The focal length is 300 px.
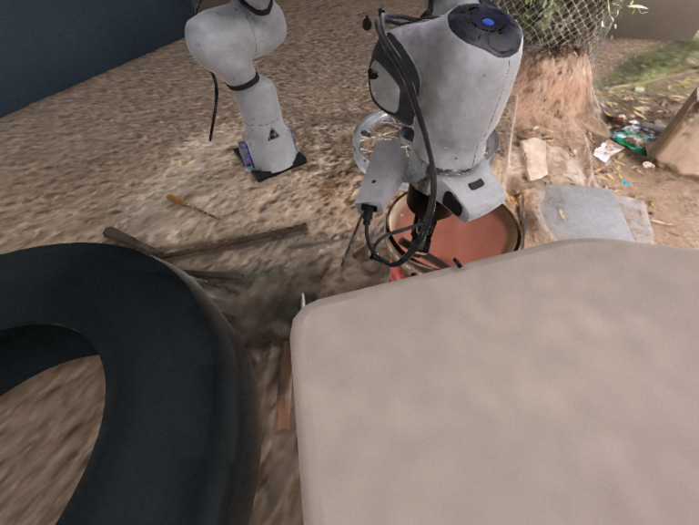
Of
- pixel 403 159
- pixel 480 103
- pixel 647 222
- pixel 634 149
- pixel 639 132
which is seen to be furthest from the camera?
pixel 639 132

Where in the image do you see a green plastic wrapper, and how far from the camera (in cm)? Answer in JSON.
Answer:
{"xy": [640, 134], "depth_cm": 134.2}

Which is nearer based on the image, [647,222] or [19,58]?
[647,222]

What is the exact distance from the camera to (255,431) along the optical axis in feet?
1.35

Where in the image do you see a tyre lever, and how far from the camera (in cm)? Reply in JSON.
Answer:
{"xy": [211, 276], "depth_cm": 67.4}

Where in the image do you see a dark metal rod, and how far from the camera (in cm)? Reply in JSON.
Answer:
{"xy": [226, 243], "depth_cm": 73.7}

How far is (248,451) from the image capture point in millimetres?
380

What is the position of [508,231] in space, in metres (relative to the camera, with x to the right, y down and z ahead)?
(0.260, -0.051, 0.492)

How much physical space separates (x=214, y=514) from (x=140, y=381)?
0.16 metres

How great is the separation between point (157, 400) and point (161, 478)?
0.07 meters

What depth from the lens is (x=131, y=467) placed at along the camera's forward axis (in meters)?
0.29

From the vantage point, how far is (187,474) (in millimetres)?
288

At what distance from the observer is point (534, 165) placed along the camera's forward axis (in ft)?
3.50

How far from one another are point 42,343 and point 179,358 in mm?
437

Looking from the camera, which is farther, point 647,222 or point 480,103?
point 647,222

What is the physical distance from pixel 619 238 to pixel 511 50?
2.888 feet

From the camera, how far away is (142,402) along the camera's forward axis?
32.6 centimetres

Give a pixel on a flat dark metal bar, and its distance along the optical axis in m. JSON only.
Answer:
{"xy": [132, 242], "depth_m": 0.750}

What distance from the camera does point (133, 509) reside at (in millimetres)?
266

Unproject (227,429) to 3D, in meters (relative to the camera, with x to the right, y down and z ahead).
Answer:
(-0.136, 0.187, 0.336)

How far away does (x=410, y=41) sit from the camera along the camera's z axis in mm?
313

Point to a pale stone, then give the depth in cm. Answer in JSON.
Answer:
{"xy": [531, 152], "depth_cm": 111.6}
